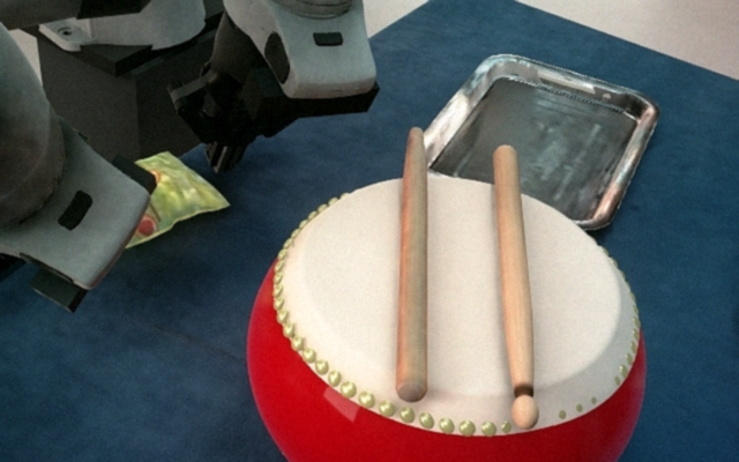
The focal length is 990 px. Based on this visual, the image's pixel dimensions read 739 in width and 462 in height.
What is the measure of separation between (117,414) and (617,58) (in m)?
0.681

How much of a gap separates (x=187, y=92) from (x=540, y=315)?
326mm

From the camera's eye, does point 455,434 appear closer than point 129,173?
Yes

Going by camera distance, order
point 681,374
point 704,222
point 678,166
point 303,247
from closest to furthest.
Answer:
1. point 303,247
2. point 681,374
3. point 704,222
4. point 678,166

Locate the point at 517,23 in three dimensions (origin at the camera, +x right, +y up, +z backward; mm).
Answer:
(165, 231, -1105)

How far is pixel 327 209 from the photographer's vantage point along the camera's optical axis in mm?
603

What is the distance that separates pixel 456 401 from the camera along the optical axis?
1.631ft

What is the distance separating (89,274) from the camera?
536 millimetres

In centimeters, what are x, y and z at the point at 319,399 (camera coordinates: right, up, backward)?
(-2.6, -8.8, -51.9)

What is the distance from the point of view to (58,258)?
53.0 centimetres

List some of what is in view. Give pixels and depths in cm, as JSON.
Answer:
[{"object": "drumstick", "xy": [409, 378], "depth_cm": 47.9}]

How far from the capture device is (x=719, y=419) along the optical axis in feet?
2.190

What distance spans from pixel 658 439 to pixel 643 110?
403 mm

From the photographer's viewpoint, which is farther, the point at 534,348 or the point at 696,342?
the point at 696,342

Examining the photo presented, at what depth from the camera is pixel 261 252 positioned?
0.757 m

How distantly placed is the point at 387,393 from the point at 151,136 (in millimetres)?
581

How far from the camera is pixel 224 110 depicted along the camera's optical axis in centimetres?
75.0

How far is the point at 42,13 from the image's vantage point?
0.482 metres
